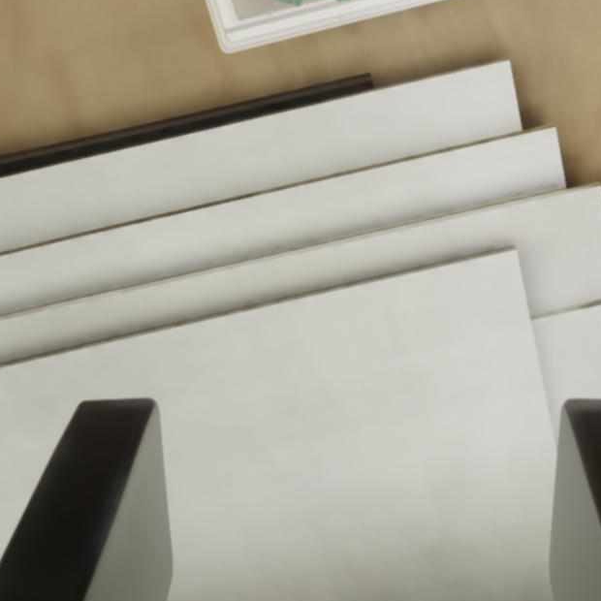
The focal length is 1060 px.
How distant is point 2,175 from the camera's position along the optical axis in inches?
10.02

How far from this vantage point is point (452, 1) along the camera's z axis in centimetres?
24.3

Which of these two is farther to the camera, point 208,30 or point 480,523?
point 480,523

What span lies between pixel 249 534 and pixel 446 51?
132 millimetres

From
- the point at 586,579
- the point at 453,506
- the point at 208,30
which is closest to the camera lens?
the point at 586,579

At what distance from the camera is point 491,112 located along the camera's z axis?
241 millimetres

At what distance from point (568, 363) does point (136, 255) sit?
108 millimetres

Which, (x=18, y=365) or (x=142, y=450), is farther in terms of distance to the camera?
(x=18, y=365)

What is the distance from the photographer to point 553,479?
268mm

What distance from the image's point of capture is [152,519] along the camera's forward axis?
0.324ft

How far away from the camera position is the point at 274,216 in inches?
9.92

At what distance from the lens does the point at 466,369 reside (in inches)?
9.99

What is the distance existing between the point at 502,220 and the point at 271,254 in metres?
0.055

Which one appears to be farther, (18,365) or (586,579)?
(18,365)

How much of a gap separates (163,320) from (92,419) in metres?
0.161

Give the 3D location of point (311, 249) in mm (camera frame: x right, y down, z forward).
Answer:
(3, -12, 248)

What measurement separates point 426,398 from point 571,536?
0.165 metres

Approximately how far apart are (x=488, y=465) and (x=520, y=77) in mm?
97

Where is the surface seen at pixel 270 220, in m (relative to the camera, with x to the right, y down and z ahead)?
(-0.007, -0.019, 0.253)

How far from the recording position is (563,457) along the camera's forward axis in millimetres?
97

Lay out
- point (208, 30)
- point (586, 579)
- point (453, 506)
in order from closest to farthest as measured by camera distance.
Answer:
point (586, 579), point (208, 30), point (453, 506)

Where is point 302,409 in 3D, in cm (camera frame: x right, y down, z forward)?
(0.1, 2.7, 26.1)

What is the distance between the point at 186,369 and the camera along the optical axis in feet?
0.841
